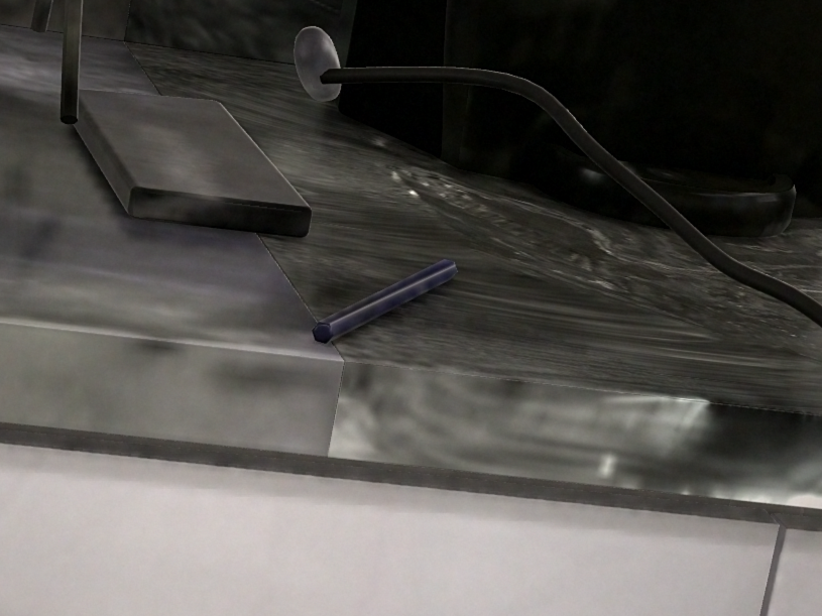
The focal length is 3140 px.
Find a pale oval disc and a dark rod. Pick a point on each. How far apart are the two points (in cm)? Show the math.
Pale oval disc: pixel (318, 57), depth: about 152.4 cm
Dark rod: pixel (325, 327), depth: about 119.0 cm
Gap in the image plane: about 12.5 cm
Depth gap = 152.4 - 119.0 = 33.4 cm
Straight-line distance = sqrt(gap in the image plane^2 + depth gap^2) = sqrt(12.5^2 + 33.4^2) = 35.7 cm
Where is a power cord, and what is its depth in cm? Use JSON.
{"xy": [673, 220], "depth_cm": 136.0}
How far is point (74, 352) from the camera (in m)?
1.154
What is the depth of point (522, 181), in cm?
155.8
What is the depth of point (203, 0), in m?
1.748
